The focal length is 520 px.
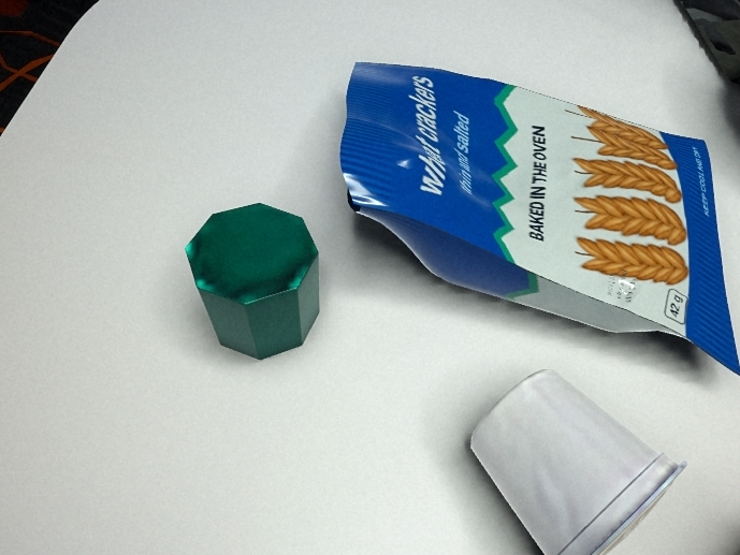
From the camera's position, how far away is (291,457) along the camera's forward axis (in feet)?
0.559

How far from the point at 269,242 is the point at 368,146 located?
0.046m

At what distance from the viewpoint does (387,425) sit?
178 mm

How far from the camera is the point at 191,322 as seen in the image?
19.5 centimetres

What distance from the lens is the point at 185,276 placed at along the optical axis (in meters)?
0.206

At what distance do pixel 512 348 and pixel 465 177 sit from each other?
6.9 cm

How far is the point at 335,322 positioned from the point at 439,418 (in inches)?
2.08

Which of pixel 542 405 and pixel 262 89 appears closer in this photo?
pixel 542 405

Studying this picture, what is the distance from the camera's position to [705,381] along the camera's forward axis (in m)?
0.194

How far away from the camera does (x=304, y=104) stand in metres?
0.268

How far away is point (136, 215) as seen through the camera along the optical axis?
0.221m

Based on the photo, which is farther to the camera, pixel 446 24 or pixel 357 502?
pixel 446 24

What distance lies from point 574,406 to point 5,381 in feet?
0.585

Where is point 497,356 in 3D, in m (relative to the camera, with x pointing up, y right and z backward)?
(-0.031, 0.049, -0.195)

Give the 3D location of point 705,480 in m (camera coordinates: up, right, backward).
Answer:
(-0.072, 0.119, -0.172)

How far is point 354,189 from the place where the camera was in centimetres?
16.7
